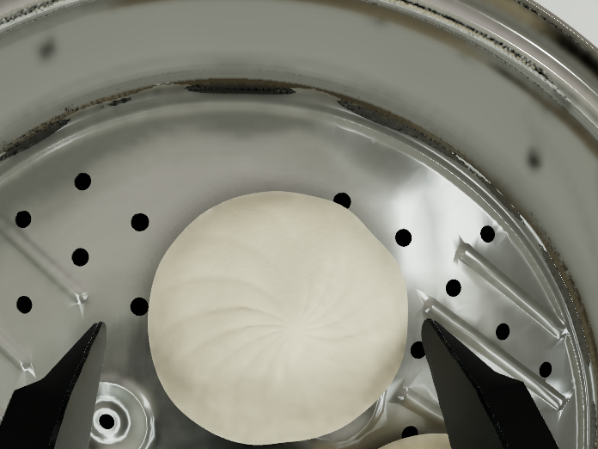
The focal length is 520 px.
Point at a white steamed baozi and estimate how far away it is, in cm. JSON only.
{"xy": [238, 290], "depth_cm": 11.2}
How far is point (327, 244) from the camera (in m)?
0.117
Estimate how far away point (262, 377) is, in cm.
10.9
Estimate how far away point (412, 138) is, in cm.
16.2
